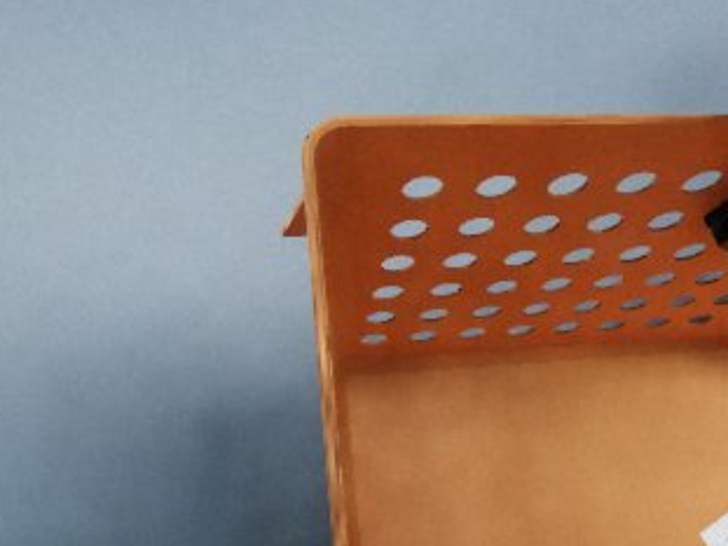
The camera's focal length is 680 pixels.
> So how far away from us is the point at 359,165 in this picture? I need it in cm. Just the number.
12.7
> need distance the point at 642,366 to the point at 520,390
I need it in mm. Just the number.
45
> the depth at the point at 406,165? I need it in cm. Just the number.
12.8
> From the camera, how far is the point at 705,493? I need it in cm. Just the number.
21.6
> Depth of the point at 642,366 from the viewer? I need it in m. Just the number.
0.231
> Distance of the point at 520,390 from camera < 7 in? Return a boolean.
false
